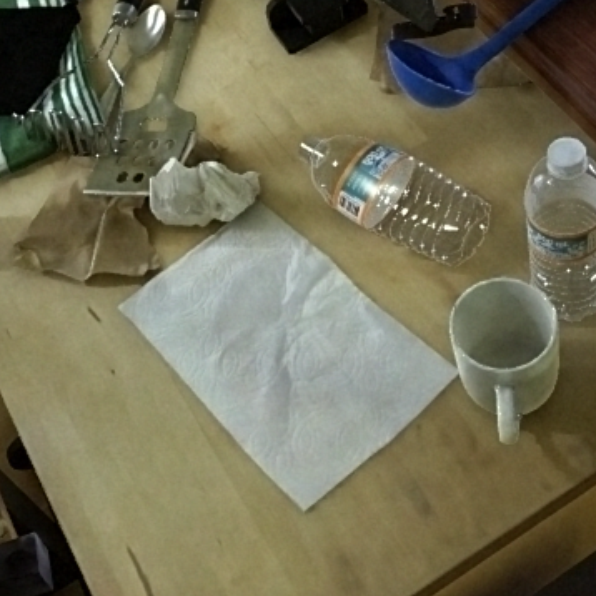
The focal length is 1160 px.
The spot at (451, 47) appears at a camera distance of 1169 mm.
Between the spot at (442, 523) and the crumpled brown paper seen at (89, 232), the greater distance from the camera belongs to the crumpled brown paper seen at (89, 232).
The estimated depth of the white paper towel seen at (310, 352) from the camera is 1023 mm.
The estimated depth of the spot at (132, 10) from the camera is 1261 mm.
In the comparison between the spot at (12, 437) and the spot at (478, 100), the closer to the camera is the spot at (478, 100).
